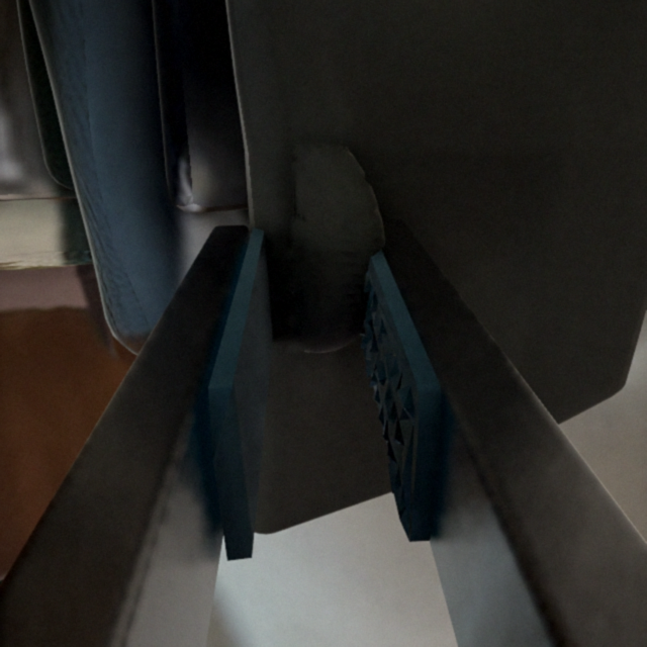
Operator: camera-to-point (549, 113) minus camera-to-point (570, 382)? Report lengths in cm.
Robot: -4.7 cm.
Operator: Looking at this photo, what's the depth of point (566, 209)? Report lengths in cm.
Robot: 12.5 cm.
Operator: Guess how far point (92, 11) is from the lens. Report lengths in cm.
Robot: 11.9 cm.
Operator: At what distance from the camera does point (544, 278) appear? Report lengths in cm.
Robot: 12.9 cm.
